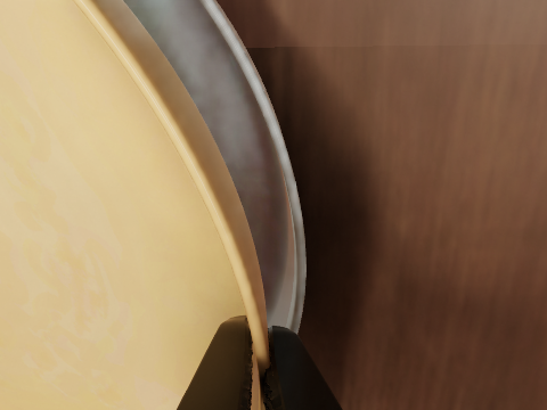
distance from camera to the point at (448, 361)?
1) 6.7 centimeters
2) 20.2 centimeters
3) 9.7 centimeters
4) 14.0 centimeters
Answer: 4
Tell me the distance from the viewpoint to the point at (479, 177).
1) 11.4 centimeters
2) 24.8 centimeters
3) 16.8 centimeters
Answer: 1
What distance separates the point at (245, 298) from the camera?
1) 7.1 centimeters
2) 4.7 centimeters
Answer: 1
How far is the point at (298, 140) away from the point at (505, 92)?
1) 4.5 centimeters
2) 19.7 centimeters
3) 12.0 centimeters
4) 7.3 centimeters
Answer: 1
Please tell me the depth of the point at (434, 161) as seen from the camera.
1) 54.2 centimeters
2) 25.0 centimeters
3) 11.6 centimeters
Answer: 3
The point at (448, 361) to the point at (245, 298), how far?
1) 9.0 centimeters
2) 15.7 centimeters
3) 27.6 centimeters
4) 48.4 centimeters
Answer: 1
